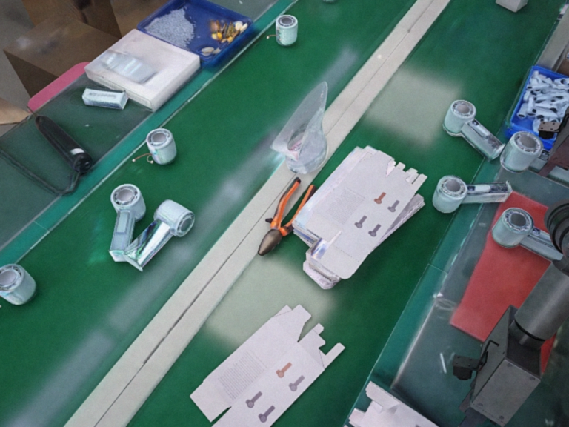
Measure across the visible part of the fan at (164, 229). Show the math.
Real span ≈ 14.8 cm
Edges: (135, 267), (182, 206)
Span in pixels = √((182 − 135)² + (267 − 206)²) = 77 px
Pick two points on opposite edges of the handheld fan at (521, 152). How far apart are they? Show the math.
Real span ≈ 7.8 cm
Edges: (507, 143), (542, 166)
Span in pixels = √((542 − 507)² + (166 − 143)²) = 42 px
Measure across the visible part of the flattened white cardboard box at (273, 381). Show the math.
Real span ≈ 13.1 cm
Edges: (239, 347), (293, 401)
Span in pixels = √((293 − 239)² + (401 − 347)²) = 76 px
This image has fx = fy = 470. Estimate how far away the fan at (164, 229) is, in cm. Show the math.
Depth = focal length × real span / span in pixels = 470 × 14.8 / 77 = 90.3 cm
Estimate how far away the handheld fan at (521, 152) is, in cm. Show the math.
Depth = focal length × real span / span in pixels = 470 × 7.8 / 42 = 87.3 cm
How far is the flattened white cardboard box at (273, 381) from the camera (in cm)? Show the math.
Depth = focal length × real span / span in pixels = 470 × 13.1 / 76 = 81.0 cm
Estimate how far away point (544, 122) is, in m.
0.859
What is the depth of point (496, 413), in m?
0.572
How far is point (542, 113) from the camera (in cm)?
111.2
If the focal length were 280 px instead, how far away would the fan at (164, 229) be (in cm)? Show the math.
Depth = focal length × real span / span in pixels = 280 × 14.8 / 77 = 53.8 cm
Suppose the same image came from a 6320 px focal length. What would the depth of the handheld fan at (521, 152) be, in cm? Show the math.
Depth = focal length × real span / span in pixels = 6320 × 7.8 / 42 = 1173.7 cm
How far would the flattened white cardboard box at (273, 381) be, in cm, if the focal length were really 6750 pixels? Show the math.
Depth = focal length × real span / span in pixels = 6750 × 13.1 / 76 = 1163.5 cm
